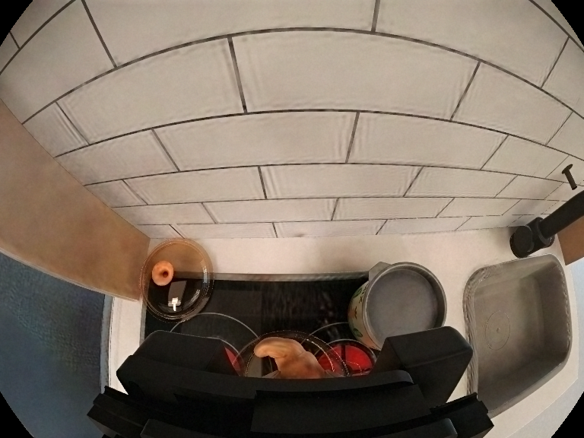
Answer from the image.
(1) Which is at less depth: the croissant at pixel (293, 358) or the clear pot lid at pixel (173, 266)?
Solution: croissant
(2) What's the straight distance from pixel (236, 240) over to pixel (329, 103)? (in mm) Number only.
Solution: 170
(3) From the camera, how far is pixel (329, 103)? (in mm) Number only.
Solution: 89
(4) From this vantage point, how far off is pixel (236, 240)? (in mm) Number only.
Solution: 227
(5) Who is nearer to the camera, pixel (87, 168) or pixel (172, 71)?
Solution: pixel (172, 71)
